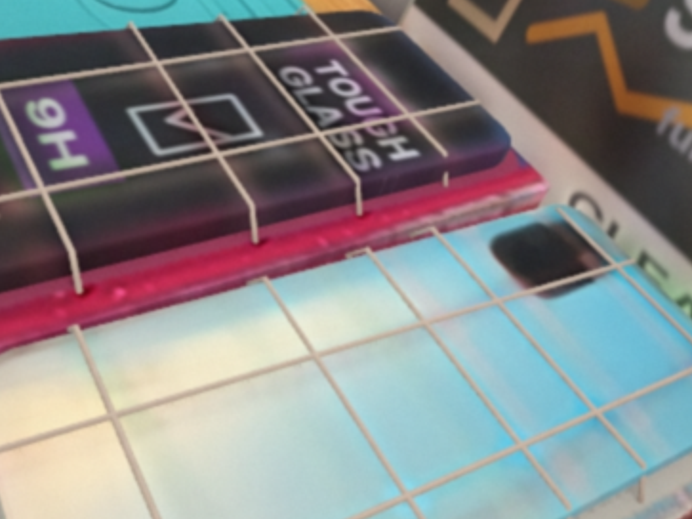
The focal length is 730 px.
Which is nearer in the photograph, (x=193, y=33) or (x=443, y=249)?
(x=443, y=249)

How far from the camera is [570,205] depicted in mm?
226

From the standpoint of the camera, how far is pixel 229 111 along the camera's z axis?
0.649 ft

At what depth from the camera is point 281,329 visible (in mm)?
160

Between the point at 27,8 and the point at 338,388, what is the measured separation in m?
0.169

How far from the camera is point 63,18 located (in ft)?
0.766

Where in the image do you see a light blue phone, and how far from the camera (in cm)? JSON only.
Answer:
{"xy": [439, 401], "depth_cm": 15.9}

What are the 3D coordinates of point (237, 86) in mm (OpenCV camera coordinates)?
(-31, -50, 206)

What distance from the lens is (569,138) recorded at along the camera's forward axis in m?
0.223

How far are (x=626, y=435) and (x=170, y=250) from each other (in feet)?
0.365

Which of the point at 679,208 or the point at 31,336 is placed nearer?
the point at 31,336

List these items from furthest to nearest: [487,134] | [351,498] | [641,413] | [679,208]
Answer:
[487,134] → [679,208] → [641,413] → [351,498]

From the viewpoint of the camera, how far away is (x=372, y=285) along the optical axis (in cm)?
17.6

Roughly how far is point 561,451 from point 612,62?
0.368 ft

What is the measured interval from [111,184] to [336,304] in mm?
60

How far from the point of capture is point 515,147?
0.238 metres

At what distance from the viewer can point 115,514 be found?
125mm

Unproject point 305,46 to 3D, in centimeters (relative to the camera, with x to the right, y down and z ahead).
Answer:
(-1.3, -6.8, 22.9)
